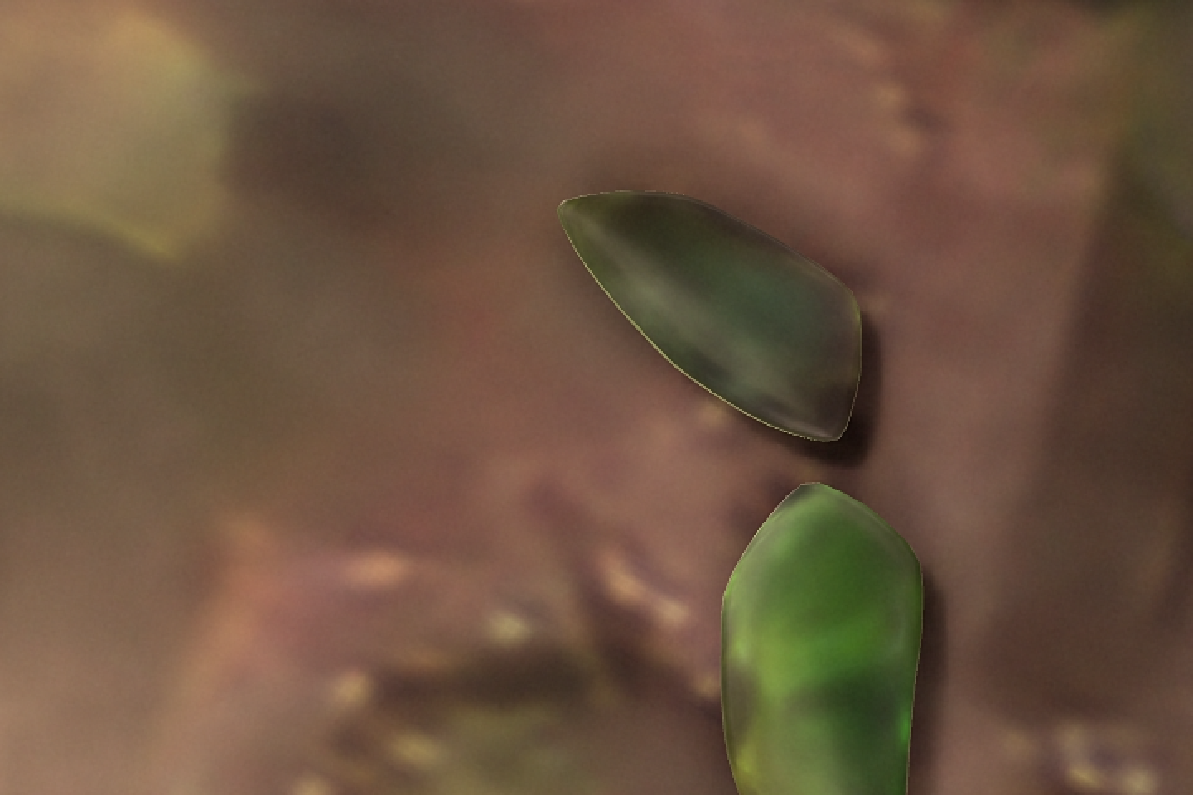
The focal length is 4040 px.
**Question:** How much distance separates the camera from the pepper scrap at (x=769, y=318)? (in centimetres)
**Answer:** ~53.5 cm.

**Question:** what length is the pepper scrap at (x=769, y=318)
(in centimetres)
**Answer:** ~4.7 cm.

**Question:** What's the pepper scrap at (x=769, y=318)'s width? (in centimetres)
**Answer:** ~2.2 cm.

